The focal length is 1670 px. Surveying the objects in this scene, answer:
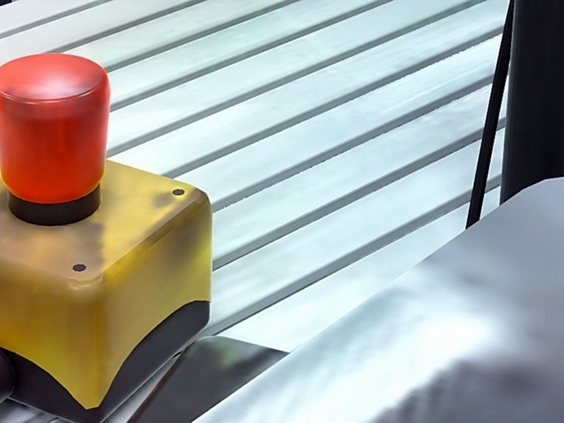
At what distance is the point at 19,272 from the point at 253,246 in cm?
13.5

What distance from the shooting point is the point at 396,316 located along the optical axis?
1.449ft

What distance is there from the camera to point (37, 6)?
0.777 metres

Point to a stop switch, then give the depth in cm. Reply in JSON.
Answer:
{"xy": [31, 275], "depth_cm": 48.4}

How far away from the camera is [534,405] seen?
1.343 ft

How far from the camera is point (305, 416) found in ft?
1.328

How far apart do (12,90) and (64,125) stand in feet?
0.060

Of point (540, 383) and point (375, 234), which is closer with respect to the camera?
point (540, 383)

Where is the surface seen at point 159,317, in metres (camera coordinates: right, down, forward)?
(-0.038, 0.033, 0.515)

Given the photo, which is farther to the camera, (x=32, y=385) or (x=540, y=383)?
(x=32, y=385)

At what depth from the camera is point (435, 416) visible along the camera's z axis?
405 mm

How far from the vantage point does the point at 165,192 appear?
1.722ft

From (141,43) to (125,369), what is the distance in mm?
267

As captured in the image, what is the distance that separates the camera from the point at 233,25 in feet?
2.529

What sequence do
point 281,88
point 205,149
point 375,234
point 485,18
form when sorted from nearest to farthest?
point 375,234 → point 205,149 → point 281,88 → point 485,18

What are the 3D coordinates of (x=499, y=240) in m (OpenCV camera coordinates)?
(0.062, 0.008, 0.476)

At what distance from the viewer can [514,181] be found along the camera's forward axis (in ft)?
1.811

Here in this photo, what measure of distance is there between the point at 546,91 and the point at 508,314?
0.370 feet
